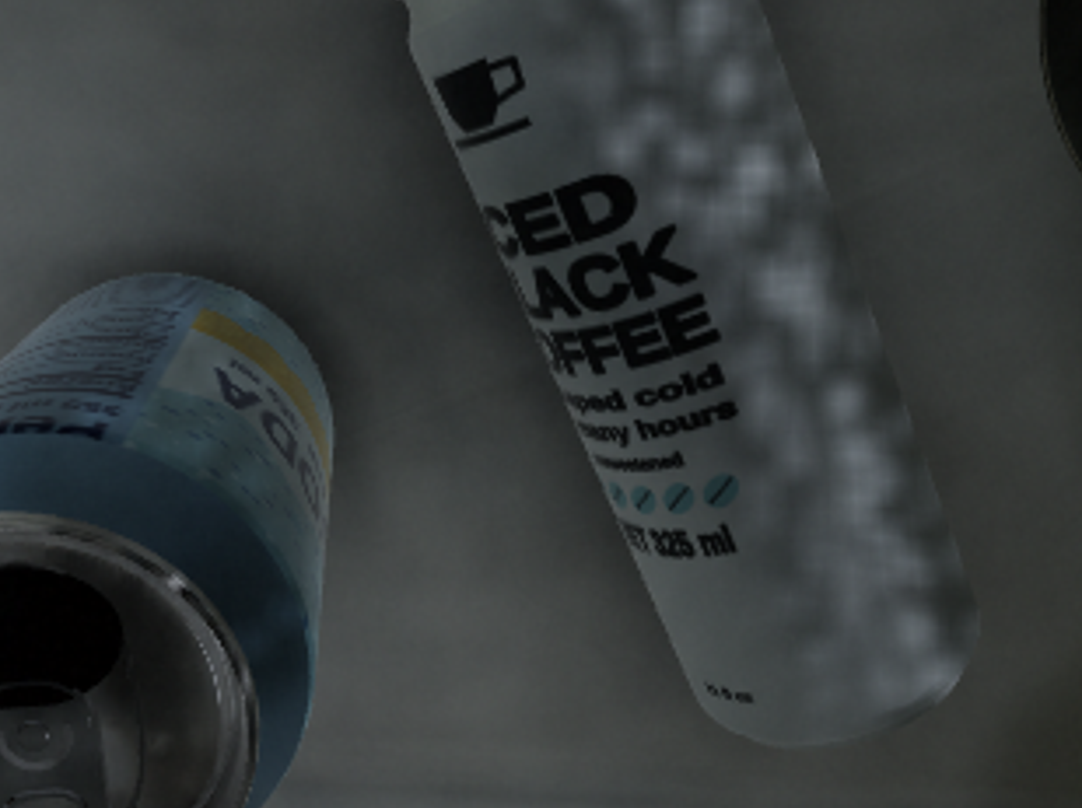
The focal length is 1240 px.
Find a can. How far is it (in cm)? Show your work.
Location: (768, 484)
Edge pixels: (559, 384), (850, 256)
Apparent size = sqrt((850 - 559)^2 + (384 - 256)^2) = 318 px
Real size: about 5.3 cm
Distance = focal length * real size / apparent size = 1240 * 5.3 / 318 = 20.7 cm
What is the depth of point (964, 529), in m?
0.272
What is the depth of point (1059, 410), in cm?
26.6
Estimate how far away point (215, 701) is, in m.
0.148
